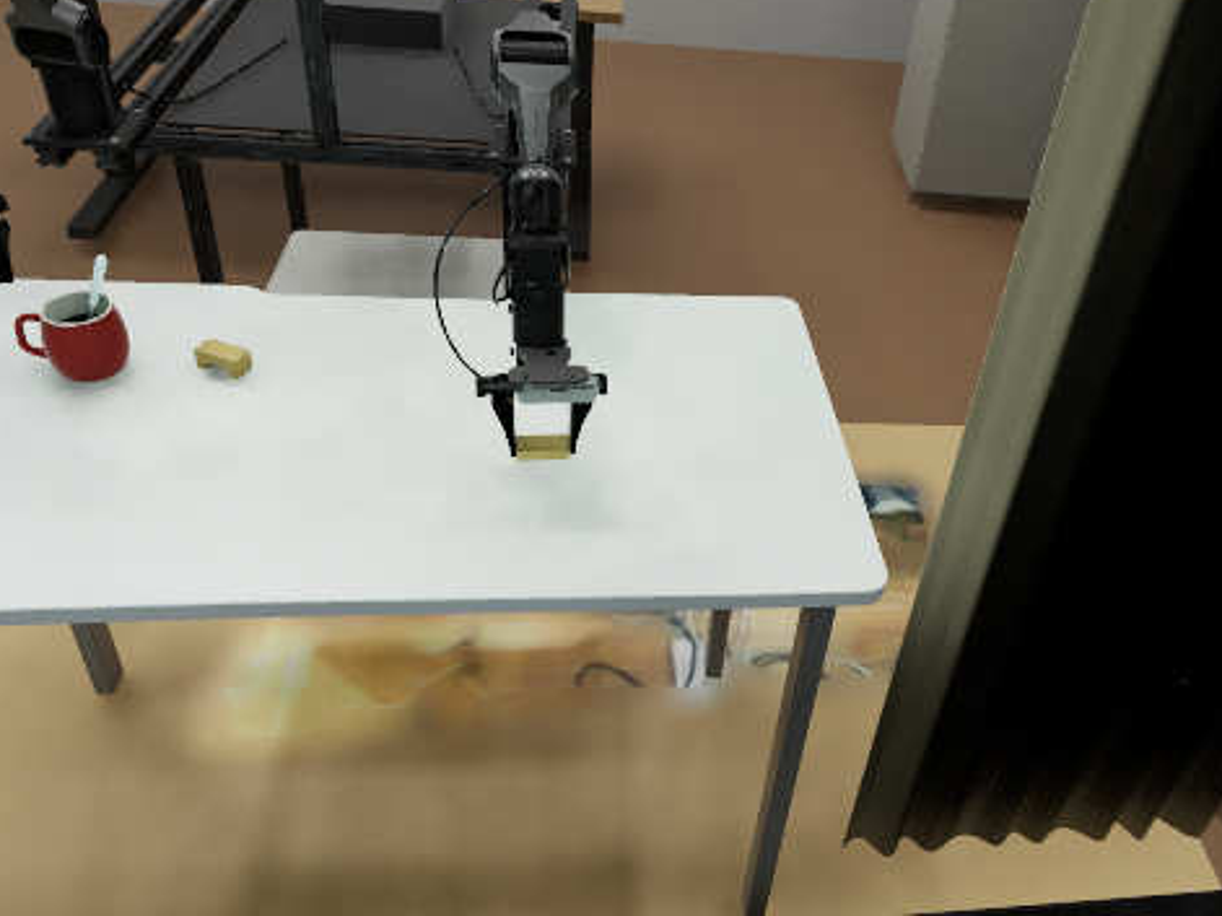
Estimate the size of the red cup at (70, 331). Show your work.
Real span ≈ 11.0 cm
Opposite edges: (54, 298), (95, 381)
Apparent span = √((95 − 54)² + (381 − 298)²) = 93 px
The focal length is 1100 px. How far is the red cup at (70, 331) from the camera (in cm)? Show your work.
Depth = focal length × real span ÷ apparent span = 1100 × 11.0 ÷ 93 = 130.1 cm
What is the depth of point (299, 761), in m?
1.833
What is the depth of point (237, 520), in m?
1.194
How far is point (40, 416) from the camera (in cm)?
128.7
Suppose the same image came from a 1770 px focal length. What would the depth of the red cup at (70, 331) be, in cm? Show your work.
Depth = focal length × real span ÷ apparent span = 1770 × 11.0 ÷ 93 = 209.4 cm
